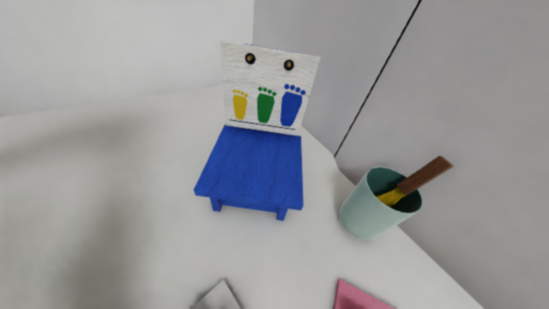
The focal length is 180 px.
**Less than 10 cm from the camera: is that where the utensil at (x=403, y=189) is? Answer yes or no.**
no

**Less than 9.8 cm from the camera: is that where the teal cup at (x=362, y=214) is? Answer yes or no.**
no

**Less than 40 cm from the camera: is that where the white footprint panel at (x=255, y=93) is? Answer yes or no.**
yes

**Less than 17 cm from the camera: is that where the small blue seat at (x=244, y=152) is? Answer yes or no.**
no

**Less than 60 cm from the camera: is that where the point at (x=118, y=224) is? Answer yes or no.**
yes

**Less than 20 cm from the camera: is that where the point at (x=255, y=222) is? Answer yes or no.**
no

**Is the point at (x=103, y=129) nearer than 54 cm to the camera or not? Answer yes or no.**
yes

